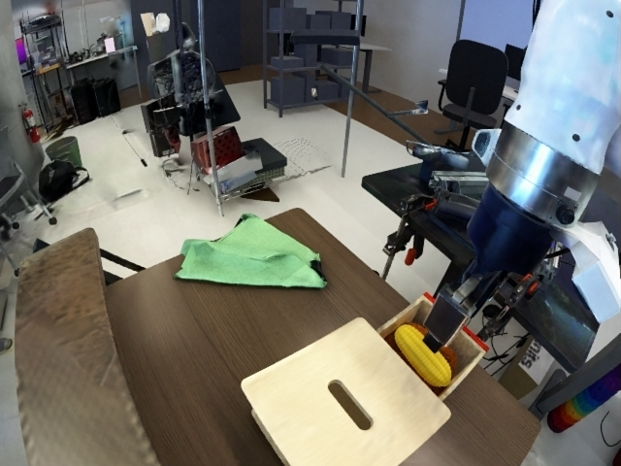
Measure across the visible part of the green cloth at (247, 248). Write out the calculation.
True size ≈ 25.5 cm
Endpoints: (183, 244), (319, 254)
Apparent size = √((319 − 183)² + (254 − 244)²) = 136 px
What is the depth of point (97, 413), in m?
0.192
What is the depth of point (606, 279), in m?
0.115
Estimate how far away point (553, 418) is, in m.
0.782
